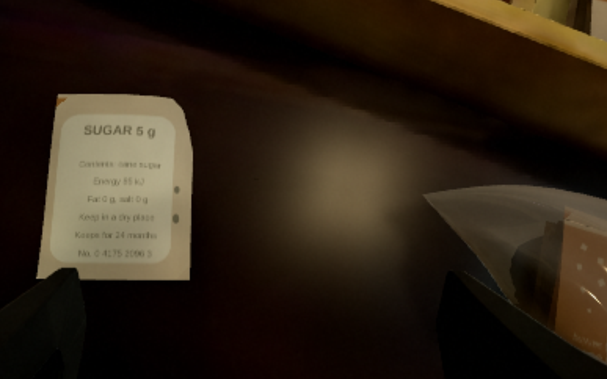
**I need to know if the point at (85, 227) is closer than 10 cm to the camera.**
no

**Check whether the distance from the camera to the point at (320, 224) exceeds 13 cm.**
yes

**how far away is the point at (397, 19) from the point at (595, 91)
(in cm) Digits only.**
6.7

